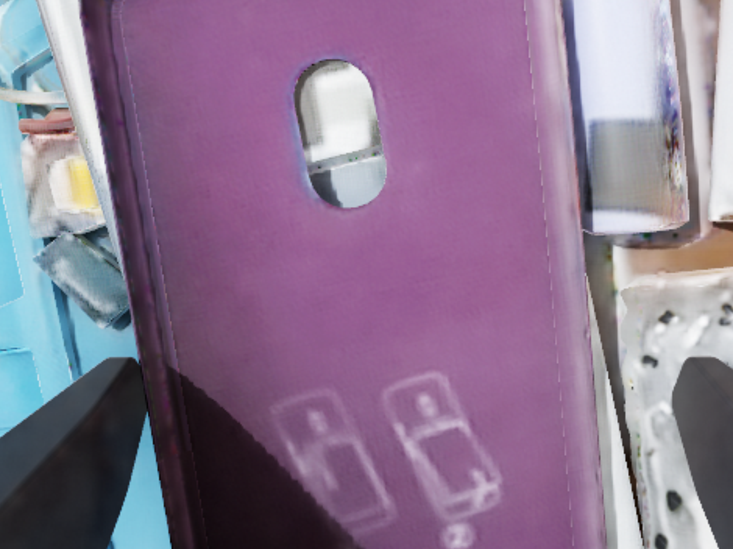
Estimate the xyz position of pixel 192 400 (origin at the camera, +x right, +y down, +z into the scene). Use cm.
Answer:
(-2.8, 2.1, 9.9)

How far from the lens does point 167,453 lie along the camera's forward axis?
3.86 inches

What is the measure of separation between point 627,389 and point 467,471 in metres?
0.034

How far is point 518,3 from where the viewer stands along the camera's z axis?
96mm

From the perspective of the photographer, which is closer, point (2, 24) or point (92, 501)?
point (92, 501)

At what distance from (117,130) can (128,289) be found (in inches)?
0.96

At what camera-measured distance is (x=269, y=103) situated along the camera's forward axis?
0.314 feet

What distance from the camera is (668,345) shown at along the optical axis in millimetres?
102

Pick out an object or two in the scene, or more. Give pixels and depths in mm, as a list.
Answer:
- small reddish bar [53, 128]: 105 mm
- purple phone back cover [320, 437]: 100 mm
- small gray block [63, 259]: 111 mm

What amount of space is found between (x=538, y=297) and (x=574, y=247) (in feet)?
0.033

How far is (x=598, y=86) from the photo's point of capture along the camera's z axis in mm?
96

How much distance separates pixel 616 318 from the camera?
0.109 metres

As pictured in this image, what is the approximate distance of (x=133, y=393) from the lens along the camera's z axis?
0.094m

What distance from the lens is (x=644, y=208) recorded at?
0.312ft

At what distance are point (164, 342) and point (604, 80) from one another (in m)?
0.082

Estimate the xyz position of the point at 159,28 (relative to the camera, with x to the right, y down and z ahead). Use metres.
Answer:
(-0.032, -0.038, 0.094)
